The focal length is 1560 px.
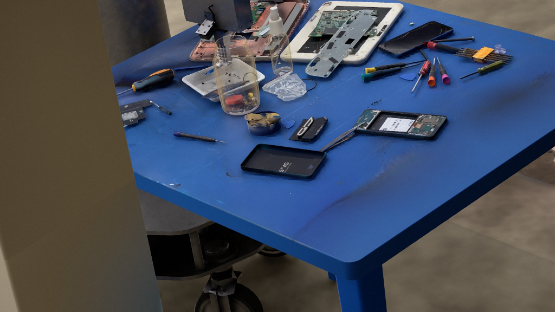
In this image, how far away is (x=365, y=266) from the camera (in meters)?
2.476

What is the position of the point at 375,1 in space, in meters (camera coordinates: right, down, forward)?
(0.210, -0.331, 3.339)

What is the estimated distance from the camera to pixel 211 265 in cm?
347.3

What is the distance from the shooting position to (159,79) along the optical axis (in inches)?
122.29

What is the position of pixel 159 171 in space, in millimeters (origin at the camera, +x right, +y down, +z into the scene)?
(-212, 29, 2809)

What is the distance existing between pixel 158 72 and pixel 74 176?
1143 mm

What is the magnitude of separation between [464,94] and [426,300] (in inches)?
35.73

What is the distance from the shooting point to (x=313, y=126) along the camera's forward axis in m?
2.860

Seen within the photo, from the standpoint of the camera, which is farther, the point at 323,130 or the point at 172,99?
the point at 172,99

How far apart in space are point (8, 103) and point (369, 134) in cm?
106.0

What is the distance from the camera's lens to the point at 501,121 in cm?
279.3

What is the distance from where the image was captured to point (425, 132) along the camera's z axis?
9.112ft

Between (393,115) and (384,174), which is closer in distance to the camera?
(384,174)

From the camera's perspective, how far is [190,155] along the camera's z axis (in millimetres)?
2849

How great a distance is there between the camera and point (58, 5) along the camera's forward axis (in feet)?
6.237

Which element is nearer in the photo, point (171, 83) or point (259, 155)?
point (259, 155)

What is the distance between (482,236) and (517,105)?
43.36 inches
